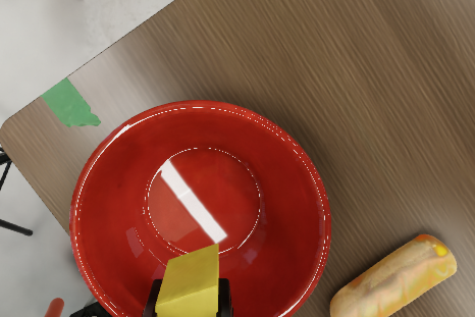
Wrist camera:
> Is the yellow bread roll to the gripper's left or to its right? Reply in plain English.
Right for the yellow bread roll.
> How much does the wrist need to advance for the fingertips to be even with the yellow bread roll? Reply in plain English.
The yellow bread roll is 6.5 cm ahead.
